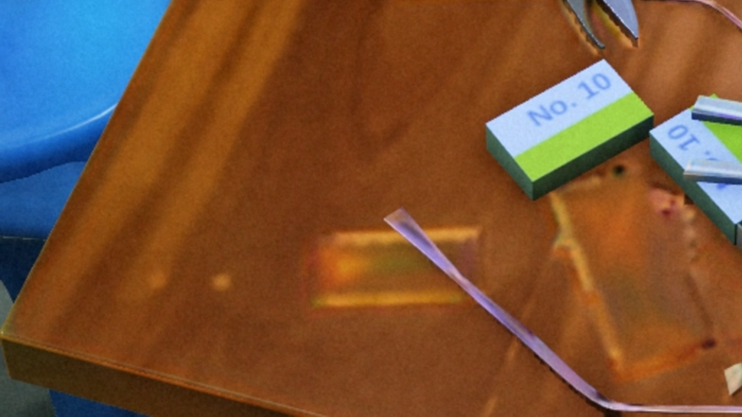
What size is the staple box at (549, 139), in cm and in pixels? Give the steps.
True span ≈ 5.5 cm
Edges: (502, 166), (635, 92)
Span in the image = √((635 - 502)² + (166 - 92)²) = 152 px
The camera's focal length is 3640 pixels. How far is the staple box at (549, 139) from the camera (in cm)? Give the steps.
Depth = focal length · true span / span in the image = 3640 · 5.5 / 152 = 131.7 cm
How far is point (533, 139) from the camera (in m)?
1.303
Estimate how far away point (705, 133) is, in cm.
130.1
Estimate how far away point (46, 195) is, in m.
1.801
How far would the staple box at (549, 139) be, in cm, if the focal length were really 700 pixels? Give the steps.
Depth = focal length · true span / span in the image = 700 · 5.5 / 152 = 25.3 cm
